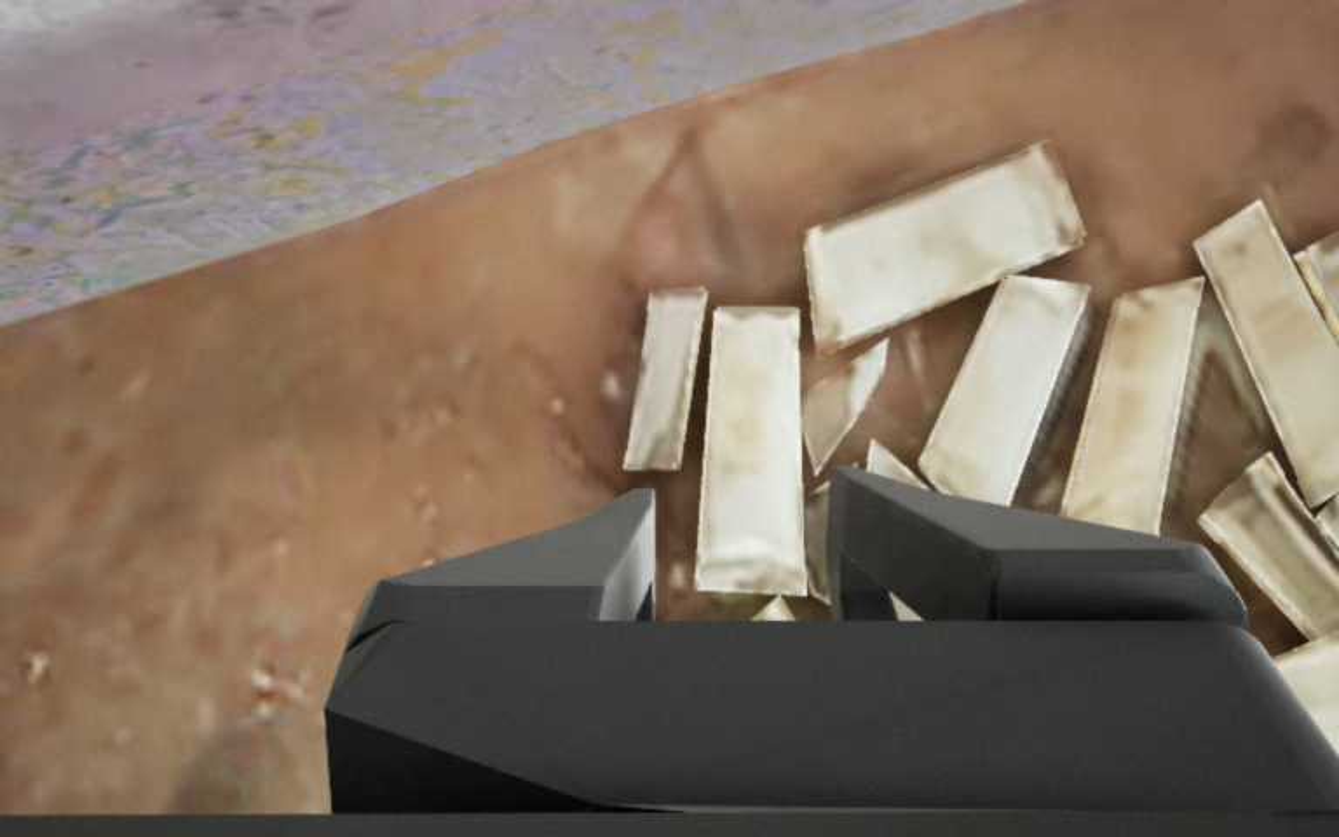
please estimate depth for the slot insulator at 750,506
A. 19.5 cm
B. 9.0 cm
A. 19.5 cm
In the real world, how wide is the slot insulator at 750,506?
1.4 cm
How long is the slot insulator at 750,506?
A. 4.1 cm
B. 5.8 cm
A. 4.1 cm
